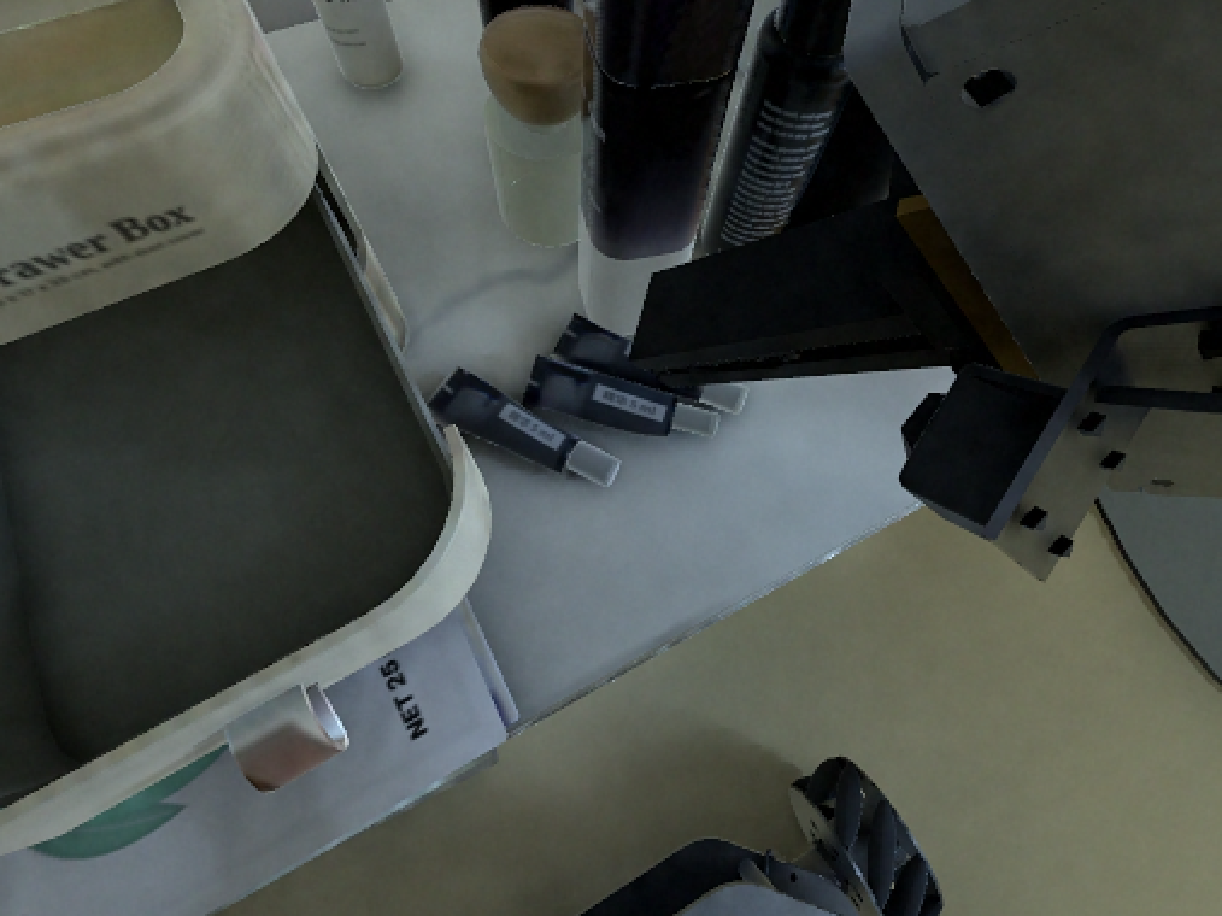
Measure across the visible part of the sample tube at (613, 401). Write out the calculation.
Physical span ≈ 6.5 cm
Opposite edges: (528, 379), (671, 417)
Span in the image = sqrt((671 - 528)^2 + (417 - 379)^2) = 148 px
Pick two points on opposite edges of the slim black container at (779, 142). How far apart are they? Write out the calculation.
Physical span ≈ 3.7 cm
Opposite edges: (730, 128), (821, 154)
Span in the image = sqrt((821 - 730)^2 + (154 - 128)^2) = 95 px
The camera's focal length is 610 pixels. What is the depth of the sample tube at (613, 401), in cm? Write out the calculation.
Depth = focal length * physical span / span in the image = 610 * 6.5 / 148 = 26.8 cm
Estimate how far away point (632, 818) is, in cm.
83.3
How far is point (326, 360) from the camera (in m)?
0.202
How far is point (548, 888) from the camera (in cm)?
79.8
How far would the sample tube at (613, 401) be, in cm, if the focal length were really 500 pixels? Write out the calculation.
Depth = focal length * physical span / span in the image = 500 * 6.5 / 148 = 22.0 cm
